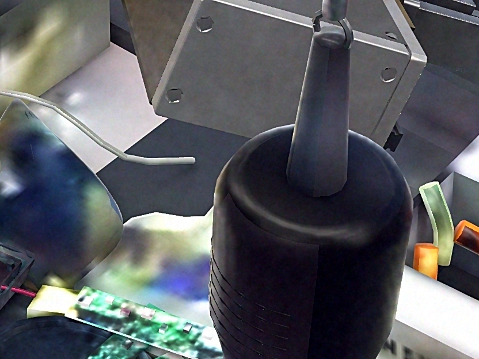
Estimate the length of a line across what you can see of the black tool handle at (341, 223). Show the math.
Actual span ≈ 5.1 cm
Edge pixels: (213, 217), (411, 227)
Apparent span = √((411 − 213)² + (227 − 217)²) = 198 px
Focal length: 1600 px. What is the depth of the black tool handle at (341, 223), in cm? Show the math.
Depth = focal length × actual span ÷ apparent span = 1600 × 5.1 ÷ 198 = 41.2 cm
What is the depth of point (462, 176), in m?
0.716
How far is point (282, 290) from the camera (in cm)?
40.6
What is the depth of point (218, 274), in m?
0.423
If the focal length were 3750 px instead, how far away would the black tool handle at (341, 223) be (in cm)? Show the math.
Depth = focal length × actual span ÷ apparent span = 3750 × 5.1 ÷ 198 = 96.6 cm
